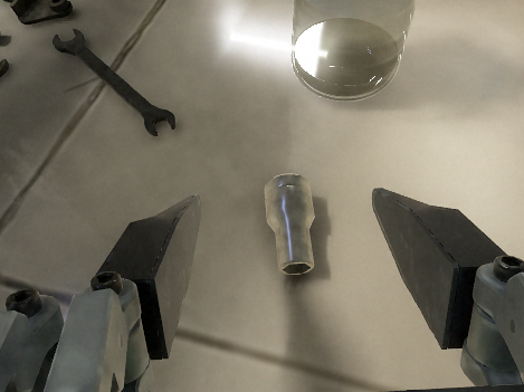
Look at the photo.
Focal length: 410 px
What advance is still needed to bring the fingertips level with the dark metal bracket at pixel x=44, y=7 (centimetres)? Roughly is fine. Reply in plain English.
The approach-axis offset between the TCP and the dark metal bracket at pixel x=44, y=7 is 19 centimetres.
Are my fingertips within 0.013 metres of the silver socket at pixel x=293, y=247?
no
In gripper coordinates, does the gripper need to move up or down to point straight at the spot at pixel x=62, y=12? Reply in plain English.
To aim directly at the spot at pixel x=62, y=12, the end effector must shift, in its own frame, up.
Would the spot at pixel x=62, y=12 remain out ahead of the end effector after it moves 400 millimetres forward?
no
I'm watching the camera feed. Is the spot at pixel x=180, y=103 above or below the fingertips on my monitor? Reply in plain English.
In the image, the spot at pixel x=180, y=103 is above the fingertips.
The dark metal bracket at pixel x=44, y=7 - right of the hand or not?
no
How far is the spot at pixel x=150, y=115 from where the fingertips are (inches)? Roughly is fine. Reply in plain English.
The spot at pixel x=150, y=115 is located 5 inches from the end effector's fingertips.
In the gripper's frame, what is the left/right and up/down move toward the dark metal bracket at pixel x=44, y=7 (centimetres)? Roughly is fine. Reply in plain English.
The sideways and vertical offset from the gripper's axis to the dark metal bracket at pixel x=44, y=7 is 16 centimetres to the left and 7 centimetres up.
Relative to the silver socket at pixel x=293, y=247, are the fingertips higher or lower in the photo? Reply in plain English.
In the photo, the fingertips appear higher than the silver socket at pixel x=293, y=247.
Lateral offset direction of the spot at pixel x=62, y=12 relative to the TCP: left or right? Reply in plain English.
Relative to the gripper, the spot at pixel x=62, y=12 is on the left.
